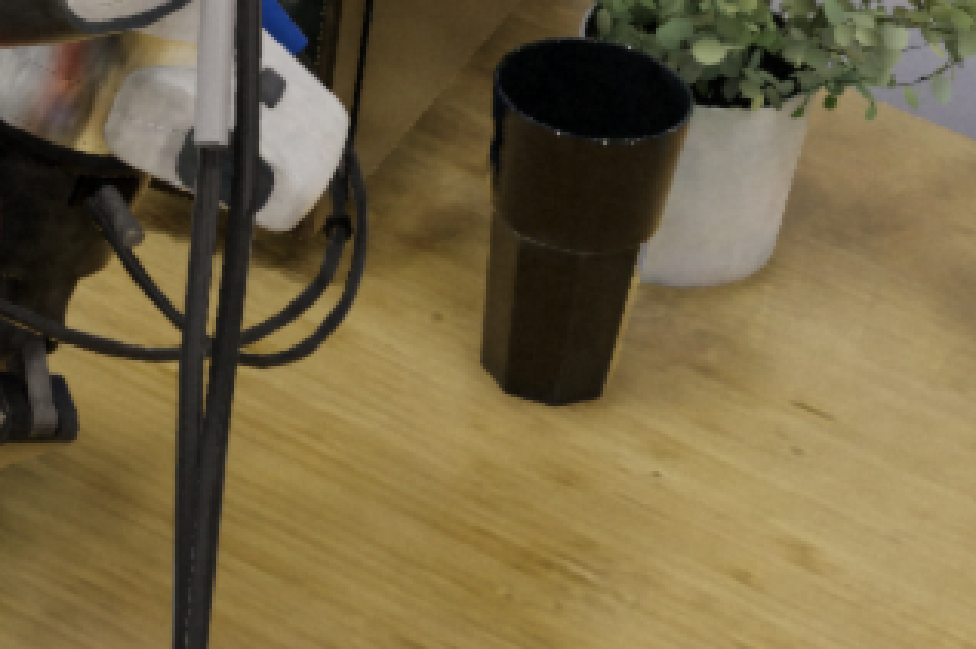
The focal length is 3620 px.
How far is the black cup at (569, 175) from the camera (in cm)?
142.4
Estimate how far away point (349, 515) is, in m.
1.36
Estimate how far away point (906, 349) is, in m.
1.51
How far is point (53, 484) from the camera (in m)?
1.34
